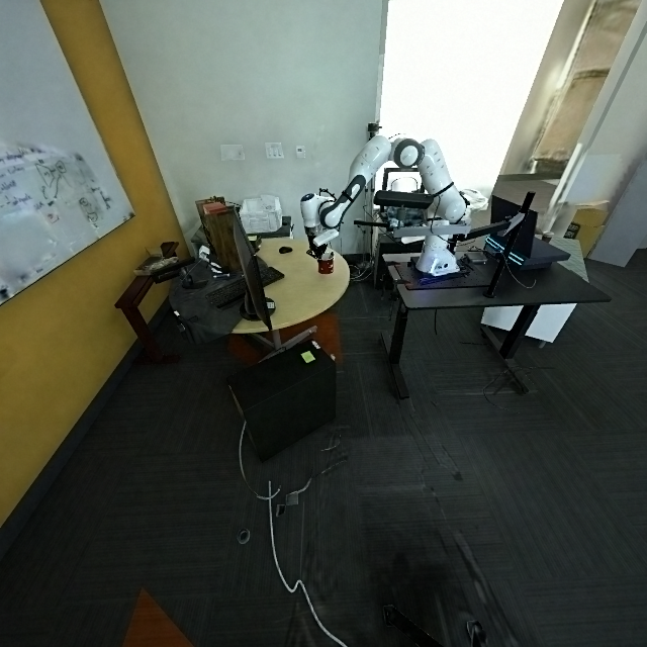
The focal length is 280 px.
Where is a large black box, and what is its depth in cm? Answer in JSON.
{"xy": [293, 392], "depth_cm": 133.4}
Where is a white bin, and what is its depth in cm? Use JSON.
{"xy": [267, 213], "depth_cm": 253.1}
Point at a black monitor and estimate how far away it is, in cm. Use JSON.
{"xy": [260, 310], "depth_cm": 113.3}
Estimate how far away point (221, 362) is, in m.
2.113
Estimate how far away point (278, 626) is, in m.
1.044
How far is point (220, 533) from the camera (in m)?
1.275
